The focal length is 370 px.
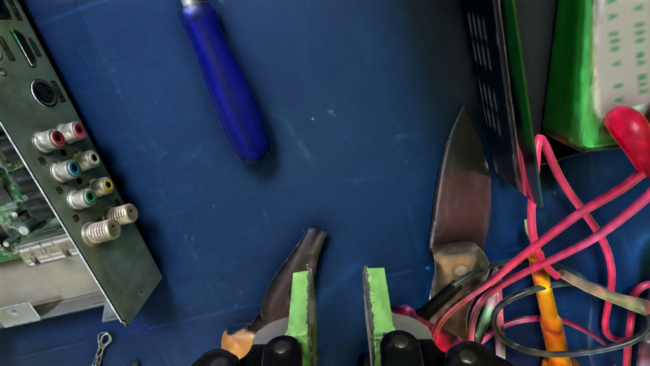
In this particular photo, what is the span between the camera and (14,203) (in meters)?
0.185

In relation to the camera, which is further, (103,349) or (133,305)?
(103,349)

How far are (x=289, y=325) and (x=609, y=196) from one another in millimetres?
130

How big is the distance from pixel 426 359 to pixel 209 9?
5.93 inches

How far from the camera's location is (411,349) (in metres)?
0.107

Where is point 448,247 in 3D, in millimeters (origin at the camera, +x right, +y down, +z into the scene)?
(66, 34, 194)

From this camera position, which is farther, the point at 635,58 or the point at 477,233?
the point at 477,233

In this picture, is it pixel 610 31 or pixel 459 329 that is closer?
pixel 610 31

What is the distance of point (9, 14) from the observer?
0.494 feet

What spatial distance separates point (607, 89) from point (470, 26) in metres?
0.057

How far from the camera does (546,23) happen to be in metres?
0.153

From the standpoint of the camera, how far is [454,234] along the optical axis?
19.5 centimetres

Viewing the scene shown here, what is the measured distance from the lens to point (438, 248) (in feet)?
0.639

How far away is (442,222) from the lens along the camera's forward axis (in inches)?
7.58

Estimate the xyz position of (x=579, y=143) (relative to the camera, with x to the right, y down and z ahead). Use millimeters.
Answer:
(101, -16, 146)

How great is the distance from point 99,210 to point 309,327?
12.0 centimetres

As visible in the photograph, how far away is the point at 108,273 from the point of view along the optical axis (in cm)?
17.0
